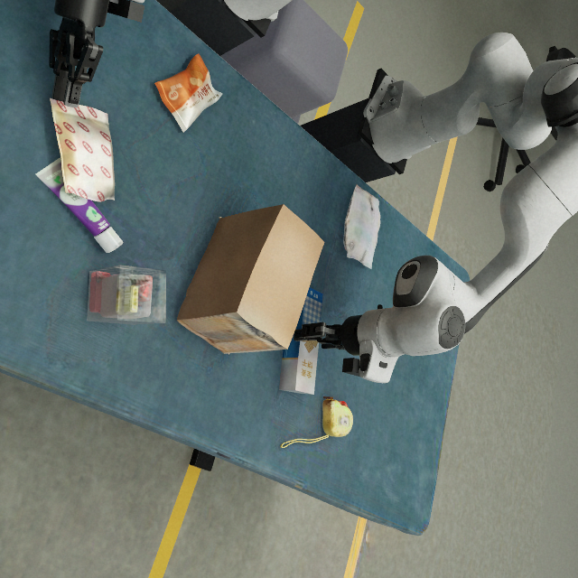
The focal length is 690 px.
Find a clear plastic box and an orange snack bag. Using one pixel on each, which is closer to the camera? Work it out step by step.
Clear plastic box: at (142, 293), depth ≈ 106.3 cm
Orange snack bag: at (191, 93), depth ≈ 125.9 cm
Comparison: 106.3 < 125.9
Closer: clear plastic box
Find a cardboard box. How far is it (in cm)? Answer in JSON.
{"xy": [259, 276], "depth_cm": 114.8}
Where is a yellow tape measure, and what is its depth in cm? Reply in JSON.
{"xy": [339, 416], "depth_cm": 142.6}
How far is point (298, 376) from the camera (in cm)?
134.7
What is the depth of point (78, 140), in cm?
108.7
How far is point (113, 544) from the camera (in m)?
1.897
